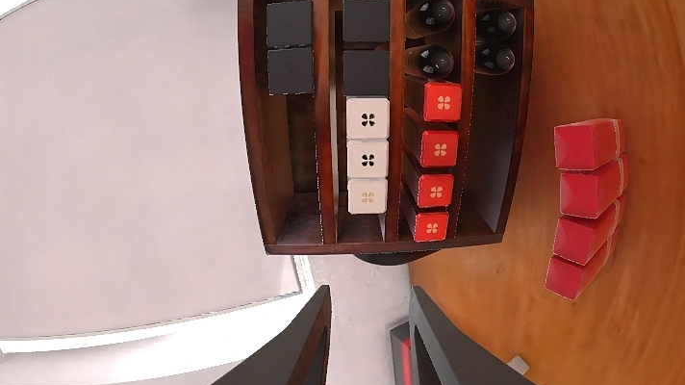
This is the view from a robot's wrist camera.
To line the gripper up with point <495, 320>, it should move 5 in to the right and 6 in down.
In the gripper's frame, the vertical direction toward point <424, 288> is down.
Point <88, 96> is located 16 in from the end effector's fingertips.
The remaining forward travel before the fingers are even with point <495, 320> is 4 in.
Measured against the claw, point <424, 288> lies right.
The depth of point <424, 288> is 15 in.
